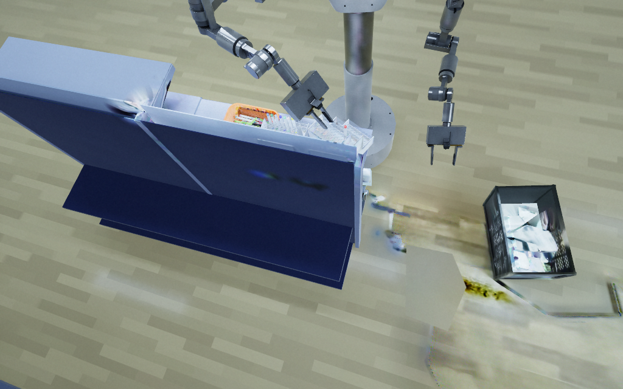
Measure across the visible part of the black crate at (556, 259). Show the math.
Actual size ≈ 56.8 cm
Opposite edges: (521, 186), (535, 279)
Apparent size = √((535 − 521)² + (279 − 186)²) = 94 px
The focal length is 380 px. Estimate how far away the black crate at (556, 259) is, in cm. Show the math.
Depth = focal length × actual size ÷ apparent size = 380 × 56.8 ÷ 94 = 229.6 cm
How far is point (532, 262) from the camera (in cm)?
226.8
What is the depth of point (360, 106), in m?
2.25
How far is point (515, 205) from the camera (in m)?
2.44
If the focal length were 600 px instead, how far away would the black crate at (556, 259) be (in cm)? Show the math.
Depth = focal length × actual size ÷ apparent size = 600 × 56.8 ÷ 94 = 362.6 cm
